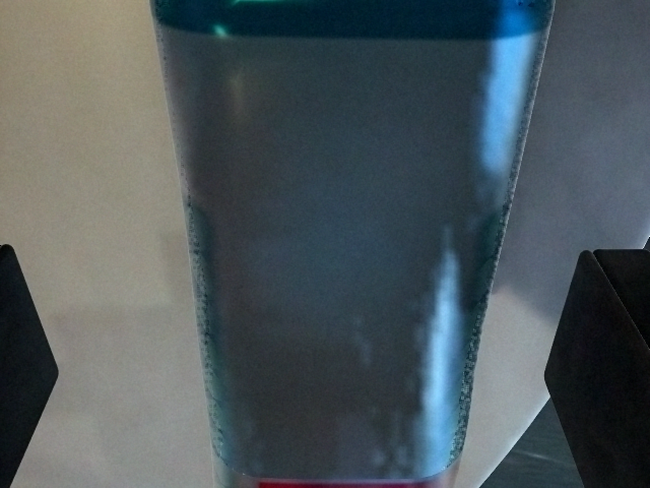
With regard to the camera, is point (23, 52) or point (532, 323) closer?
point (23, 52)

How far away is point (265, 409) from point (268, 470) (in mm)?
13

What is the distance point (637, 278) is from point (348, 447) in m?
0.041

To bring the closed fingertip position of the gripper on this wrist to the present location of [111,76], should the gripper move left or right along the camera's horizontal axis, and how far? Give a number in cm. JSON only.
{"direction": "left", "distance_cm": 3.7}

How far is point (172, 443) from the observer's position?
0.177m

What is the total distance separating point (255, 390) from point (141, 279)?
0.075m

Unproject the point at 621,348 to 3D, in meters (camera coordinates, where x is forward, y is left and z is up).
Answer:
(0.058, -0.028, -0.010)

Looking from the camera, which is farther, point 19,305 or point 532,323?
point 532,323

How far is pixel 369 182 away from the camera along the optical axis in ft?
0.194

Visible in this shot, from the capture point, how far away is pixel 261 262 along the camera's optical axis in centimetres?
6.5

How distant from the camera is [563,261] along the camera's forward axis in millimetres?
138

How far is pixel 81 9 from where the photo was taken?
4.27 inches

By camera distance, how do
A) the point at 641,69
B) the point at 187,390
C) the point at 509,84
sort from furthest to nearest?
1. the point at 187,390
2. the point at 641,69
3. the point at 509,84

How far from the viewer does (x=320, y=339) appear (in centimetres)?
7.0

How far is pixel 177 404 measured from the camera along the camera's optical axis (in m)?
0.167

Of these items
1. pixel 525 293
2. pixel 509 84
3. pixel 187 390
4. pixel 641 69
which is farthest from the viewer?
pixel 187 390

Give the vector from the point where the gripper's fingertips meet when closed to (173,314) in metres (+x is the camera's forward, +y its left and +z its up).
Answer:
(0.071, 0.033, -0.012)

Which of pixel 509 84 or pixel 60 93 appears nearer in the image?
pixel 509 84

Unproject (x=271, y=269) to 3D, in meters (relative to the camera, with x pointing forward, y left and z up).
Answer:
(0.065, 0.006, -0.003)

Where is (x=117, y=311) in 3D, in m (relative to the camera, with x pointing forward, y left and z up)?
(0.149, 0.050, -0.016)

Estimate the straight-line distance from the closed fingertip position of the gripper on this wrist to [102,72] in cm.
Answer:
6.4

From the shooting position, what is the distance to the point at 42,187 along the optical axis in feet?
0.424

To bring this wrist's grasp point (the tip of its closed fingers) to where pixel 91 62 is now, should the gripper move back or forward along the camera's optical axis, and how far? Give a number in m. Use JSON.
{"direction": "forward", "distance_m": 0.036}

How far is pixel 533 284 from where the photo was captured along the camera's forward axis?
14.2 centimetres

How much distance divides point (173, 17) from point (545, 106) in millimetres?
84
